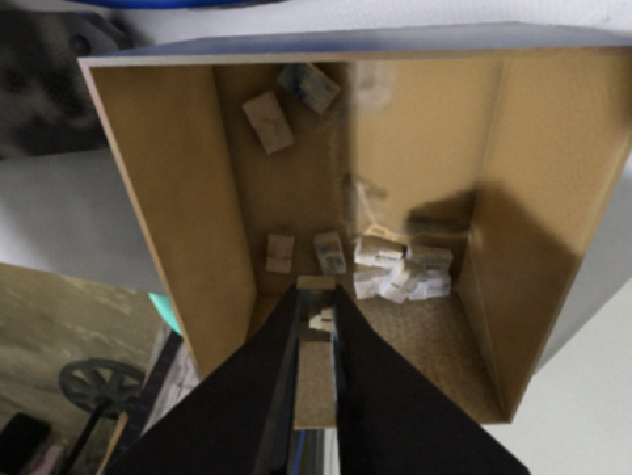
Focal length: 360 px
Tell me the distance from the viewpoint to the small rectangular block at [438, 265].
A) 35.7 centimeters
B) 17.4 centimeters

B)

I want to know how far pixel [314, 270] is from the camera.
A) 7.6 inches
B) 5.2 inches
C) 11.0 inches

A)

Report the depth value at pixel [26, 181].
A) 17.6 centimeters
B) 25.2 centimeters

A)

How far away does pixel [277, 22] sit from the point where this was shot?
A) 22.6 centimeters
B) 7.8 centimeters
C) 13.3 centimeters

C)

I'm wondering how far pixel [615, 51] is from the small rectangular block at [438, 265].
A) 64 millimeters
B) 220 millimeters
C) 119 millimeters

C)

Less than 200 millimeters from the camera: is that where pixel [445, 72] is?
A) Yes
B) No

A)

